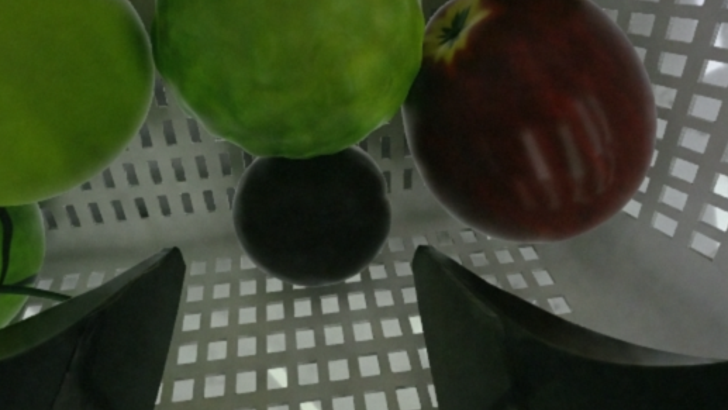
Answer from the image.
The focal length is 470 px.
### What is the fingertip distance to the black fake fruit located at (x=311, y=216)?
11 millimetres

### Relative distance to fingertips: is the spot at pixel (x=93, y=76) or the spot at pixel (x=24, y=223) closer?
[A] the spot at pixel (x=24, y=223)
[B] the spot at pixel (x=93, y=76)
B

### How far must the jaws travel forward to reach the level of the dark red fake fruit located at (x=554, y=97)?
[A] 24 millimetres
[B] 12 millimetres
B

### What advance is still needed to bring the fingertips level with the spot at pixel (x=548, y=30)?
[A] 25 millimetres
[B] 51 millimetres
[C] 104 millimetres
A

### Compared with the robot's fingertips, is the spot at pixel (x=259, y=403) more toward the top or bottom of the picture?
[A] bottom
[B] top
A

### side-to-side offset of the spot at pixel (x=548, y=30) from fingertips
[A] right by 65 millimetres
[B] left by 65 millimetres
A

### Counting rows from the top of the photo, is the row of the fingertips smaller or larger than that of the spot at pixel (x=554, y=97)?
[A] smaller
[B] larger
B

